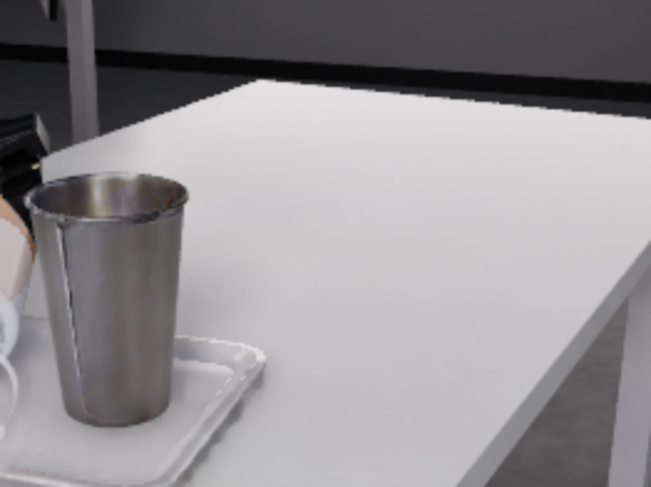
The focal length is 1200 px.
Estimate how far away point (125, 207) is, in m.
0.68
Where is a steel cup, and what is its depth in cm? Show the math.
Position in the image: (120, 334)
Endpoints: (106, 174), (106, 427)
Size in pixels = 427 − 174 = 253 px
Physical size ≈ 14.2 cm
Depth = focal length × physical size / size in pixels = 1200 × 14.2 / 253 = 67.4 cm
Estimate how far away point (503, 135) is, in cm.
129.8
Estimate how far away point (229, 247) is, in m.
0.96
